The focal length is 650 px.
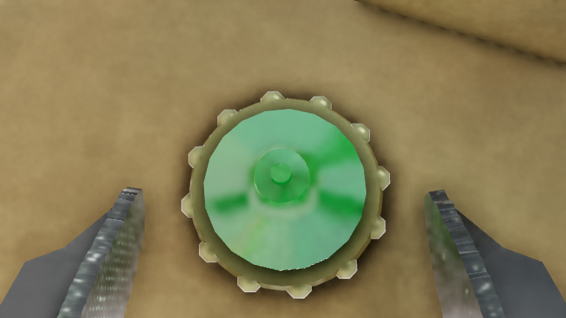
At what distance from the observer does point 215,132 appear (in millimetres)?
154

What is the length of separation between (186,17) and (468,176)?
0.082 m

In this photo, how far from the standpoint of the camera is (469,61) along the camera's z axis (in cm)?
16.3

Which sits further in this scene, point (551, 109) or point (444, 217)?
point (551, 109)

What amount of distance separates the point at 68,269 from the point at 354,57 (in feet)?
0.294

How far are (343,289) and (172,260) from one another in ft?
0.137

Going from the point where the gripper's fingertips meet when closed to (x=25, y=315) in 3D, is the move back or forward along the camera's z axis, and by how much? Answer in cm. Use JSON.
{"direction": "back", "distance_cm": 4.8}

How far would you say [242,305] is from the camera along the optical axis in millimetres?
154

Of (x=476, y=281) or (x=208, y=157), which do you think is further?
(x=208, y=157)

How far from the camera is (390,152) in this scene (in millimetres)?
159

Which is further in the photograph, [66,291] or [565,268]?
[565,268]

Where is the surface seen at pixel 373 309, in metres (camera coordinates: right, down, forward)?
(0.021, 0.035, 0.152)

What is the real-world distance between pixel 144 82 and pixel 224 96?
0.070ft

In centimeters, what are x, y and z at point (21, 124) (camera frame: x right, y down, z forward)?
(-6.7, -0.9, 16.7)

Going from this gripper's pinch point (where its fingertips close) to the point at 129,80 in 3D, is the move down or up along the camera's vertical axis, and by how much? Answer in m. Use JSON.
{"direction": "up", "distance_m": 0.029}

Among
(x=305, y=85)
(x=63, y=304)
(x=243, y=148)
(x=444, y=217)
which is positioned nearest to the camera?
(x=63, y=304)

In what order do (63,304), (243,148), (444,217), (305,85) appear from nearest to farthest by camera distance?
(63,304)
(444,217)
(243,148)
(305,85)

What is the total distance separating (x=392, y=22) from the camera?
166mm

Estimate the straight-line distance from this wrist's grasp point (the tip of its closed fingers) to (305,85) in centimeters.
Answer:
3.3

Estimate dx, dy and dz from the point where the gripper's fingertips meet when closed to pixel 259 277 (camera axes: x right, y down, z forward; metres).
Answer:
(-0.005, 0.018, 0.000)

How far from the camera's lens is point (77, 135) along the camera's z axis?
6.51 inches

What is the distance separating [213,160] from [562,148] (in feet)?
0.276

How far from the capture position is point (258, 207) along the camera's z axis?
0.448 feet

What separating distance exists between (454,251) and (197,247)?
0.067 meters

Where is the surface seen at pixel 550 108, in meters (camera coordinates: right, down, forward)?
(0.066, -0.012, 0.159)

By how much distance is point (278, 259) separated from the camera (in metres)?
0.142

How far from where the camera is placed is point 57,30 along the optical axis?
17.1cm
